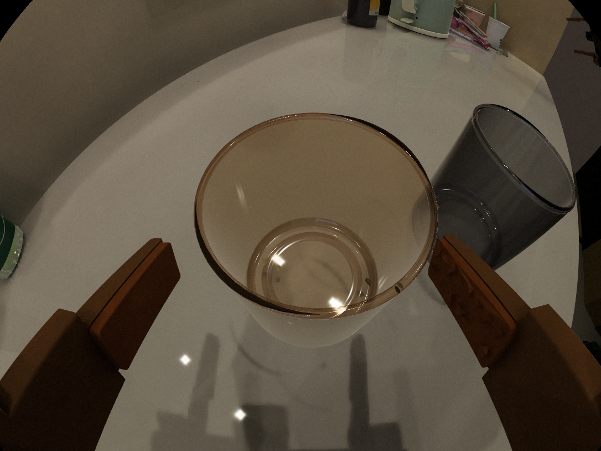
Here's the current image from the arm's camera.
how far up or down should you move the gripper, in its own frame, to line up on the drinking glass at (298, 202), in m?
Shift 0.010 m down.
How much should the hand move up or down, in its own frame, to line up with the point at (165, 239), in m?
Shift 0.041 m down.
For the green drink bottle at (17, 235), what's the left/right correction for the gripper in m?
Looks like 0.339 m left.
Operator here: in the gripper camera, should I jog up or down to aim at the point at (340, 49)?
Up, in the image.
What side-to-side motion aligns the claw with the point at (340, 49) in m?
0.057 m right, approximately.
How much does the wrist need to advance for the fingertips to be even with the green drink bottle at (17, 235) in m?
0.085 m in the pointing direction.
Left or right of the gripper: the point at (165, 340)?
Hmm, left.
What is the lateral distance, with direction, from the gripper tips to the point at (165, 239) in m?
0.099 m left, roughly.
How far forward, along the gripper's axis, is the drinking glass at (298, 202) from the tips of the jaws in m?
The drinking glass at (298, 202) is 0.073 m ahead.
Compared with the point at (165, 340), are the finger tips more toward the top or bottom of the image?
The finger tips are closer to the top edge than the point at (165, 340).
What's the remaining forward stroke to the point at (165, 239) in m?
0.088 m more.
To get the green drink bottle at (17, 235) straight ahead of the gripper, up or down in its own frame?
You'd move down.
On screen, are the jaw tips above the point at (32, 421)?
Yes.
